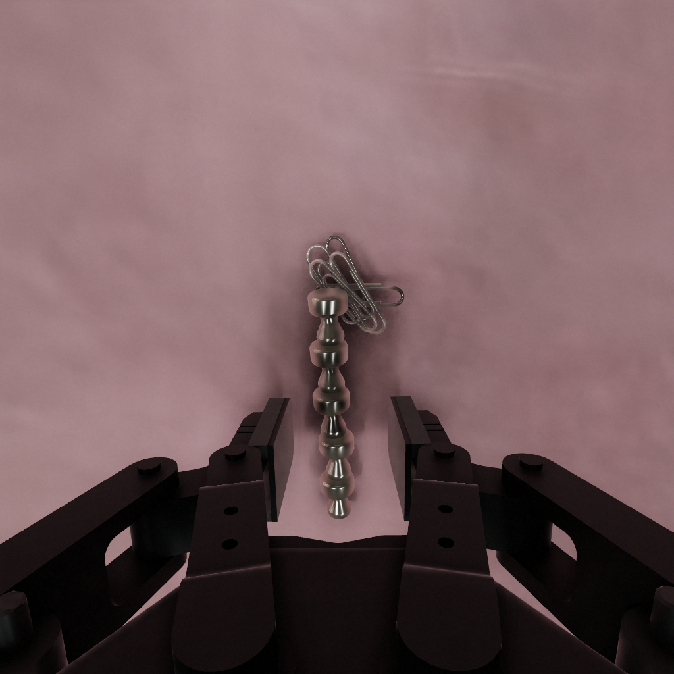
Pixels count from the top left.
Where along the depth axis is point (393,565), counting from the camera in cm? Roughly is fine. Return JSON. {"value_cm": 8}
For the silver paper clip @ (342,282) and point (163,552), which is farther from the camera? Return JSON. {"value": "silver paper clip @ (342,282)"}
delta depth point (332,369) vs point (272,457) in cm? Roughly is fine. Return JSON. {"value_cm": 3}
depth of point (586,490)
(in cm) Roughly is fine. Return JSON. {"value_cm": 10}
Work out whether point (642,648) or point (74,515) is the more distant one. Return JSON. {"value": "point (74,515)"}
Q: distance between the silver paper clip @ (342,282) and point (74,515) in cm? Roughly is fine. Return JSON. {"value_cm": 9}
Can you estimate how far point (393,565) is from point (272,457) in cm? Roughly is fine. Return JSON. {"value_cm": 5}
